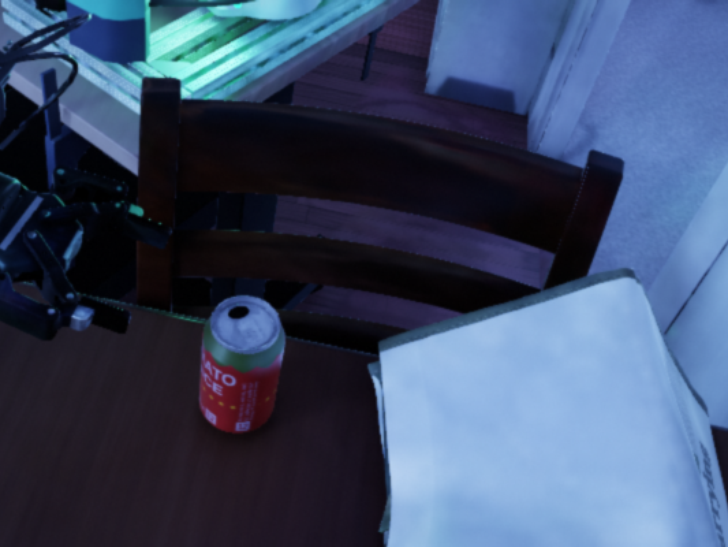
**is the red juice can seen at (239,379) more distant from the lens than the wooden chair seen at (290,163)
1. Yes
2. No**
2

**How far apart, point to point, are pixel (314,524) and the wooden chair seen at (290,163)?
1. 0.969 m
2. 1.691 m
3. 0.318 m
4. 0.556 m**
3

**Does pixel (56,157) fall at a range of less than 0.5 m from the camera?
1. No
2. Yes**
1

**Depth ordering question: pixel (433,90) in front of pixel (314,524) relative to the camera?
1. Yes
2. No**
2

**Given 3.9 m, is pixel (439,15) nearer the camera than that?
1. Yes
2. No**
1

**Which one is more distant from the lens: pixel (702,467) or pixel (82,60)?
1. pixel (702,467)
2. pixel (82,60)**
2

